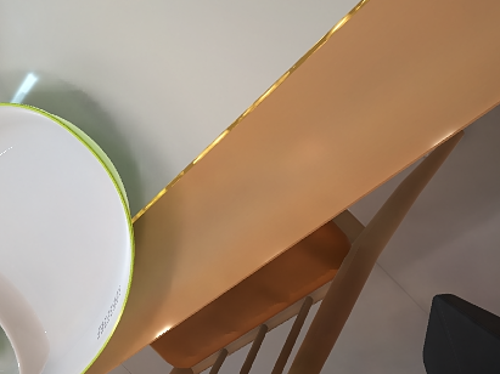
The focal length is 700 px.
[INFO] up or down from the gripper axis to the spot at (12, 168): down
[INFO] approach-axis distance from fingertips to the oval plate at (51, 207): 34 centimeters
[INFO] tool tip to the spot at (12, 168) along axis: 36 centimeters
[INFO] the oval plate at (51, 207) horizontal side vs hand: left
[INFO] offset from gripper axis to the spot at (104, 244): left: 3 centimeters / down: 20 centimeters
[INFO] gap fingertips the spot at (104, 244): 38 centimeters
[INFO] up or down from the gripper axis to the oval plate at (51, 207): down
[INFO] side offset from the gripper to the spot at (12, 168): left: 9 centimeters
